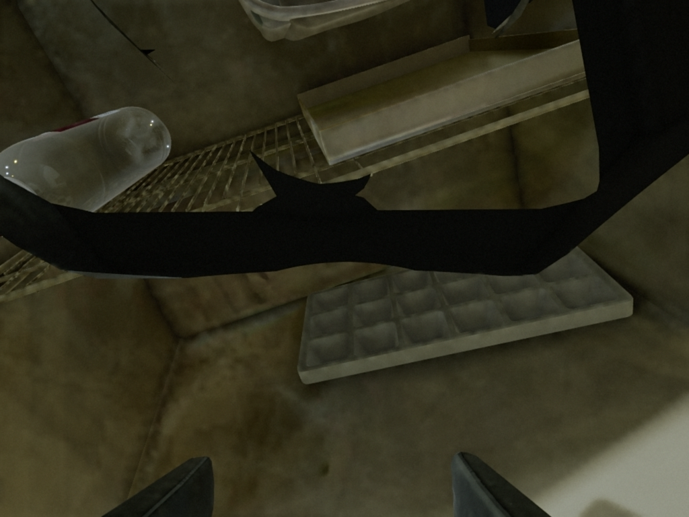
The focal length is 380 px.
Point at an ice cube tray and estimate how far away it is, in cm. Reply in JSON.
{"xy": [401, 297], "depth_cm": 34.9}
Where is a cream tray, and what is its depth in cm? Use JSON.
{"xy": [354, 113], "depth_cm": 28.9}
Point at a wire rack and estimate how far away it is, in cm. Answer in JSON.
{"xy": [483, 130], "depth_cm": 16.8}
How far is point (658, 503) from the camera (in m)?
0.187
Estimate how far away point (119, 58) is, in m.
0.370
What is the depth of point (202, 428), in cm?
31.2
